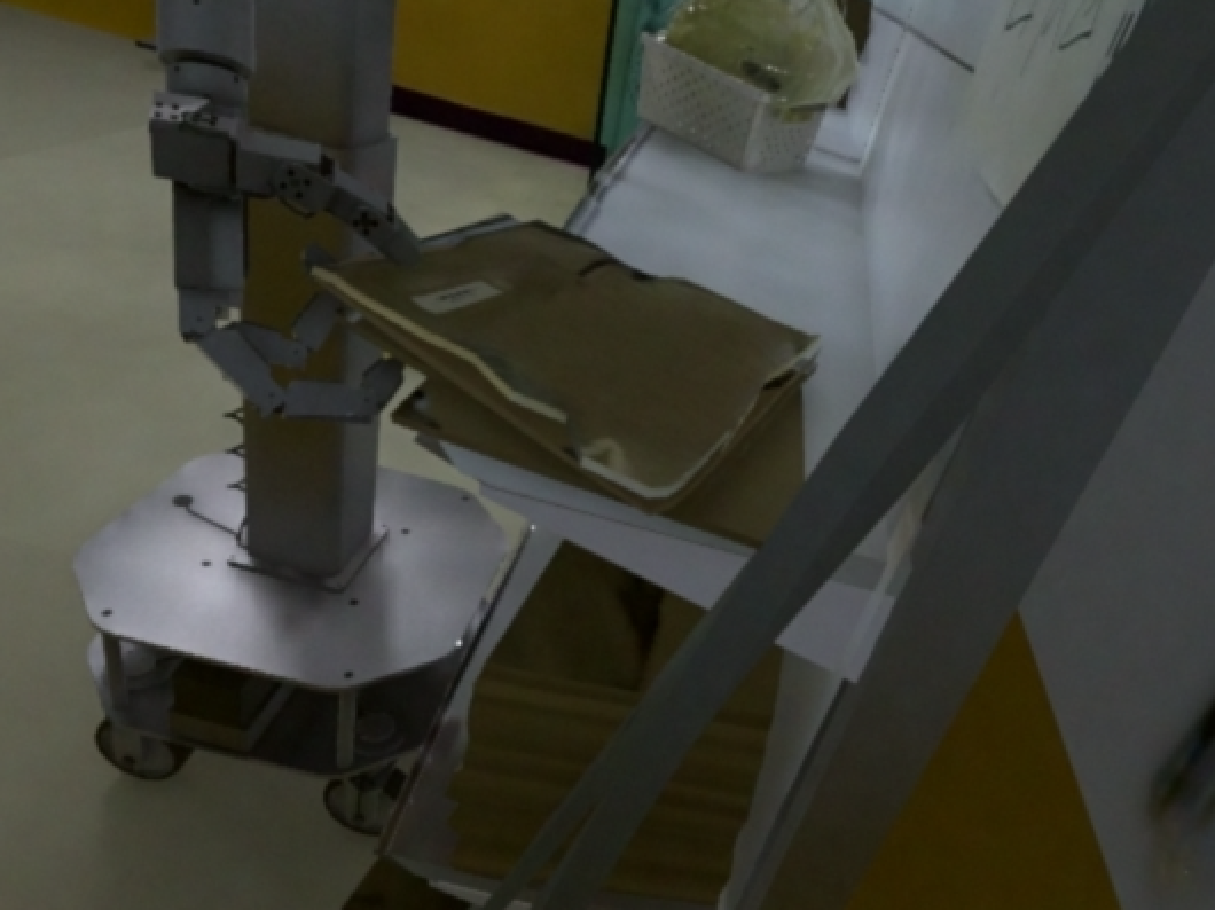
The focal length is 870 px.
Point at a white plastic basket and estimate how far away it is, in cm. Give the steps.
Pixel: (652, 113)
Endpoints: (639, 82), (811, 145)
Apparent size = √((811 − 639)² + (145 − 82)²) = 183 px
Physical size ≈ 23.4 cm
Distance from the camera = focal length × physical size ÷ apparent size = 870 × 23.4 ÷ 183 = 111.2 cm
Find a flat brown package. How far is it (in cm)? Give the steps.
Pixel: (661, 354)
Endpoints: (366, 261), (742, 420)
Apparent size = √((742 − 366)² + (420 − 261)²) = 408 px
Physical size ≈ 26.1 cm
Distance from the camera = focal length × physical size ÷ apparent size = 870 × 26.1 ÷ 408 = 55.7 cm
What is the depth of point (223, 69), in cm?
50.5
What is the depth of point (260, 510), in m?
1.237
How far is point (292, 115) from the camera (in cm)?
96.7
